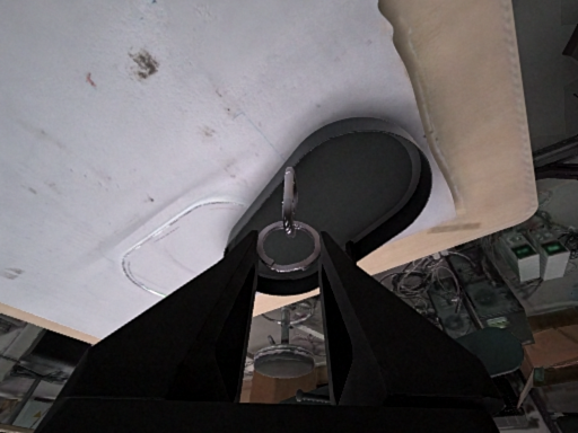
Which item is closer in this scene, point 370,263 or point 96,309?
point 370,263

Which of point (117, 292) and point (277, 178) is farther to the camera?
point (117, 292)

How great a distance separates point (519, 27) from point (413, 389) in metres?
1.047

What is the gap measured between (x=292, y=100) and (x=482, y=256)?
1.391 meters

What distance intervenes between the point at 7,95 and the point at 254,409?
0.358 m

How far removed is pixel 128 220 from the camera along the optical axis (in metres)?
0.345

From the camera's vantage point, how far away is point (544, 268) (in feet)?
3.788

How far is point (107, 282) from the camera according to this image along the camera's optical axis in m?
0.450

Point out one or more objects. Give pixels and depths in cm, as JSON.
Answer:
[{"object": "silver keychain hardware", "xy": [292, 267], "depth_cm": 10.4}, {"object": "stool", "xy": [301, 363], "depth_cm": 120.6}]

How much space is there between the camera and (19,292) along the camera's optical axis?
483 mm

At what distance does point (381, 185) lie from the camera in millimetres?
290

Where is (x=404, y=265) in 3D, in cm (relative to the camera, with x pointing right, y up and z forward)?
(64.0, -27.2, 141.2)

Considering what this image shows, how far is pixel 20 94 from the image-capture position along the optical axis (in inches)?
9.39

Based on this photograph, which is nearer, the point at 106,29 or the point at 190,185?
the point at 106,29

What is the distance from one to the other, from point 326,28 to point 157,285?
45.3 cm

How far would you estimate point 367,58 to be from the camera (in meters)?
0.211

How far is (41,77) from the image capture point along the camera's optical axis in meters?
0.228

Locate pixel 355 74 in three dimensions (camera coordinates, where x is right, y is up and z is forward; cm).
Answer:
(5.7, 12.2, 21.9)
